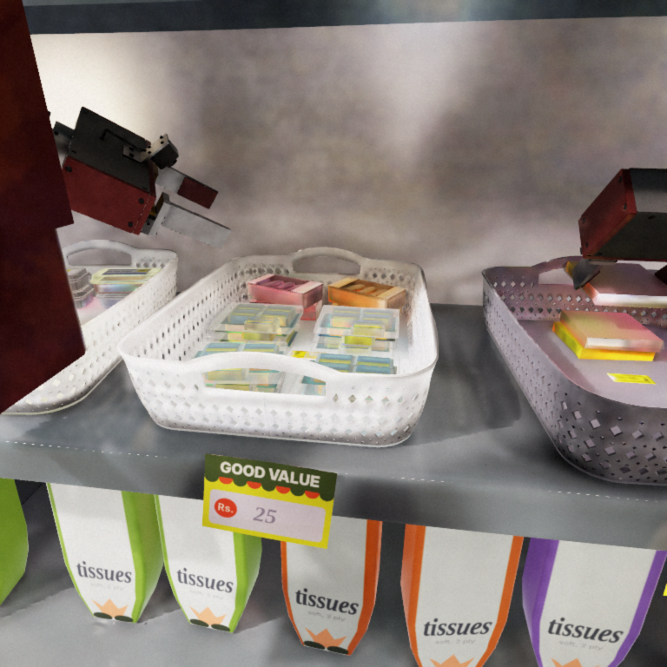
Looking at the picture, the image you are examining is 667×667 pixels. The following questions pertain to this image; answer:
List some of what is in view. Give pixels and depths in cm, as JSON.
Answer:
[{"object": "price card", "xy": [245, 508], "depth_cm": 34.0}, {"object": "white basket", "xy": [156, 382], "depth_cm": 34.2}, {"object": "eraser packet", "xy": [349, 323], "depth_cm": 48.8}]

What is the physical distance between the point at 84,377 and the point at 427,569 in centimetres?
39.3

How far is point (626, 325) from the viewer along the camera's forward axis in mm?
503

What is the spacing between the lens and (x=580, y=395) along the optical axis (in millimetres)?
298

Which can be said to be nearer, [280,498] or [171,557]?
[280,498]

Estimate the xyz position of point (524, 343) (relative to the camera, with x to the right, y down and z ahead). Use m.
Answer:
(0.169, 0.009, 0.393)

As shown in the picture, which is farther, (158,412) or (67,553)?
(67,553)

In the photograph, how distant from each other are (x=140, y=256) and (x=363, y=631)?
58.3 cm

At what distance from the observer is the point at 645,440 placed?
0.288m

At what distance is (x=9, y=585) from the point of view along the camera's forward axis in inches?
24.39

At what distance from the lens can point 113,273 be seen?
0.607 metres

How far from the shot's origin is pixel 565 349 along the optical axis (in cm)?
50.9

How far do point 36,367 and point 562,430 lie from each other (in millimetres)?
358

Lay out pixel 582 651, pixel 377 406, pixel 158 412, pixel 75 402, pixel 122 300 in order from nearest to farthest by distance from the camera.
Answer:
pixel 377 406 < pixel 158 412 < pixel 75 402 < pixel 122 300 < pixel 582 651

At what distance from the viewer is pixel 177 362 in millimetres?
327

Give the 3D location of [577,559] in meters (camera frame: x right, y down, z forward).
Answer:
(0.255, 0.236, 0.463)

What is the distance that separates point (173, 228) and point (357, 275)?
0.262 meters

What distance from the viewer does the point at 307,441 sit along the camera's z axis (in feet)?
1.173
